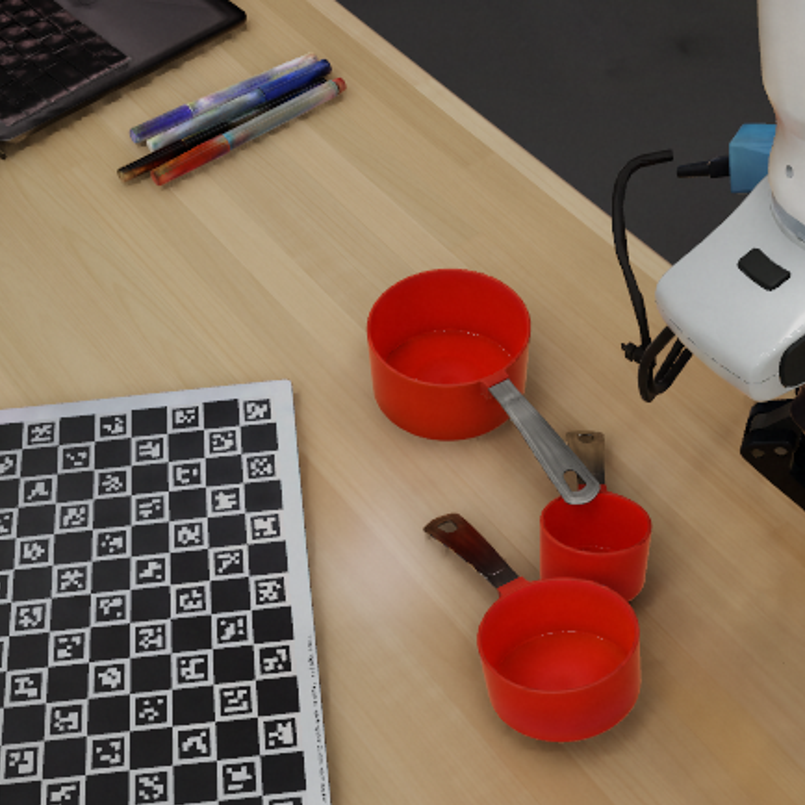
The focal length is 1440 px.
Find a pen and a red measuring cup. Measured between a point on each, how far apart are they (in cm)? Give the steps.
Pen: pixel (216, 101), depth ≈ 96.8 cm
Red measuring cup: pixel (542, 666), depth ≈ 67.7 cm
Difference in the image plane ≈ 38.1 cm
Depth difference = 96.8 - 67.7 = 29.1 cm
Distance = √(difference in the image plane² + depth difference²) = √(38.1² + 29.1²) = 47.9 cm
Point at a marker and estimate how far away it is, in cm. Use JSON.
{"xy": [319, 93], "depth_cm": 96.5}
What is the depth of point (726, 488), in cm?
74.6
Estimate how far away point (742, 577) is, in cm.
71.0
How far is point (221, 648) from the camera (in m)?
0.694
